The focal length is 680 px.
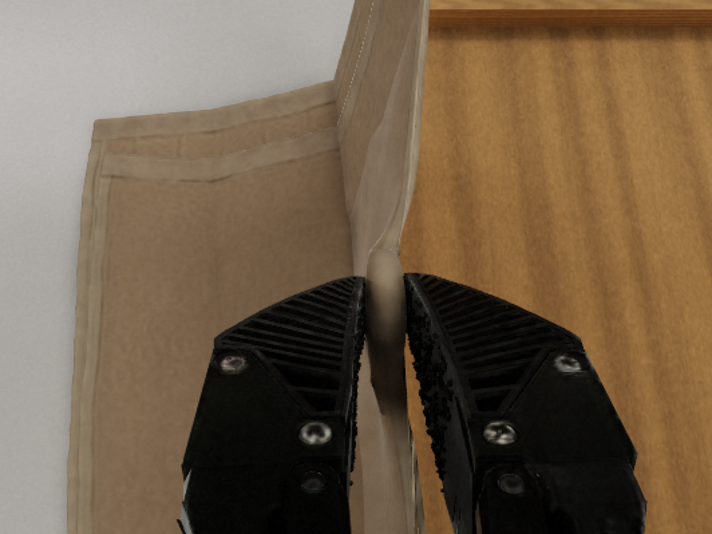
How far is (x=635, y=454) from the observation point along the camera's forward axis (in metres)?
0.102

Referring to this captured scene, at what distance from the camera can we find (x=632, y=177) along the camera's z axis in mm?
419

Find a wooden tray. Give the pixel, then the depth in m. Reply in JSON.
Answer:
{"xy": [633, 8], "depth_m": 0.443}

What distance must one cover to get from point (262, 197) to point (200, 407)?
30.3cm

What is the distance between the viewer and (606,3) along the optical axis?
44.5 cm

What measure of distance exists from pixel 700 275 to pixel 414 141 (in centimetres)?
26.5

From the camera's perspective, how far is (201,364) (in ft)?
1.252

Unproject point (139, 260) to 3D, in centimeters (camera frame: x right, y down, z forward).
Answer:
(-12.9, -0.4, 40.3)

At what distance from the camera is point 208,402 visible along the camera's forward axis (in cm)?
11.4

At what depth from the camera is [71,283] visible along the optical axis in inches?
16.00

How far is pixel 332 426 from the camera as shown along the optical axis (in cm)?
10.8

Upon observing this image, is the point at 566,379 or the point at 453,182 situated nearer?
the point at 566,379

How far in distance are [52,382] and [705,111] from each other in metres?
0.434

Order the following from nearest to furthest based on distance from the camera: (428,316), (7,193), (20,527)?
(428,316) → (20,527) → (7,193)

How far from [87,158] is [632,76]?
1.180ft

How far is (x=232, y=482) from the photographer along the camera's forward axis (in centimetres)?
9.6

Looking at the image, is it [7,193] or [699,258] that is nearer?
[699,258]

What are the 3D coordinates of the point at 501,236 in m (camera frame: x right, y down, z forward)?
(0.087, -0.019, 0.406)
